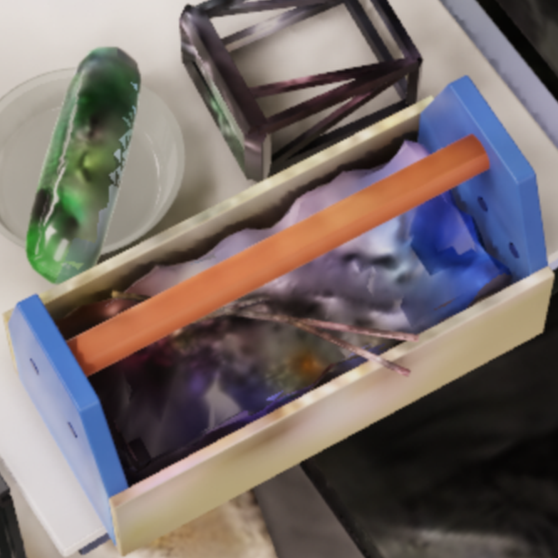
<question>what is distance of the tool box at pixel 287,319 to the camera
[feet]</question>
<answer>4.3</answer>
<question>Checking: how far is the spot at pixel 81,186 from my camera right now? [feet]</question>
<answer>4.4</answer>
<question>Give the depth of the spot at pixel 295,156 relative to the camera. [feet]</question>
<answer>4.6</answer>
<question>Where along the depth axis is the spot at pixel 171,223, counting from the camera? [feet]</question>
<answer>4.6</answer>
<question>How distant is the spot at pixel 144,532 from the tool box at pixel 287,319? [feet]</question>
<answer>0.4</answer>
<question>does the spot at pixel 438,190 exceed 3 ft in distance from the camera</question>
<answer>yes</answer>
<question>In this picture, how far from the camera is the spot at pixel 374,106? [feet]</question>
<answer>4.7</answer>
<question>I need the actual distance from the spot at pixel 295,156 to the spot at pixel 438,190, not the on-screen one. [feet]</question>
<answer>0.5</answer>
